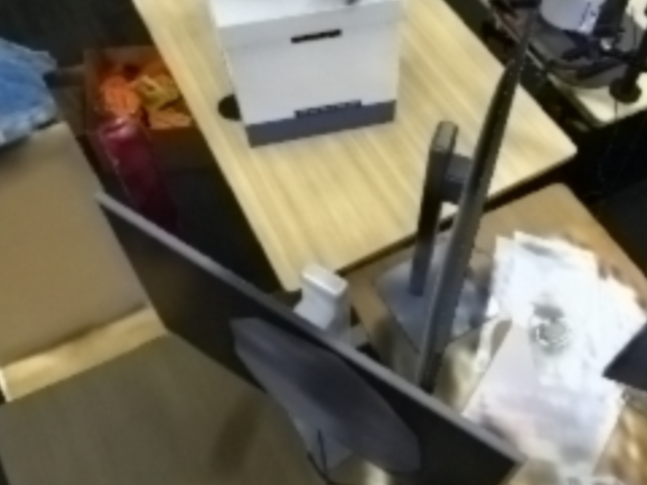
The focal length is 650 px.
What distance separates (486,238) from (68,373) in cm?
84.7

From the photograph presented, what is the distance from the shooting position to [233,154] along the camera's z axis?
57.21 inches

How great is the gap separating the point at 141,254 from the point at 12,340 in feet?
1.74

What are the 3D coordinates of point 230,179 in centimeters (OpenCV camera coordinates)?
(-17.3, -11.9, 141.5)

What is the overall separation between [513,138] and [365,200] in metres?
0.39

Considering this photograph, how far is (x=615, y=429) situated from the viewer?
1099 mm

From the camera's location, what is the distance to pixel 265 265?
2244mm

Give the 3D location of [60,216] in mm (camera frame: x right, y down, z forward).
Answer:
(-513, -38, 1467)

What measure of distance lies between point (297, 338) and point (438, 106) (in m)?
0.91

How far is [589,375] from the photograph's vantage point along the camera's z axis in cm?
116.4

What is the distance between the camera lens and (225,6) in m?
1.24

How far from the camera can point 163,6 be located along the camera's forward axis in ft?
5.68

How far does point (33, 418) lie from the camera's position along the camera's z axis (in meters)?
1.17

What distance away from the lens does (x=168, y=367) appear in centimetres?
121.5
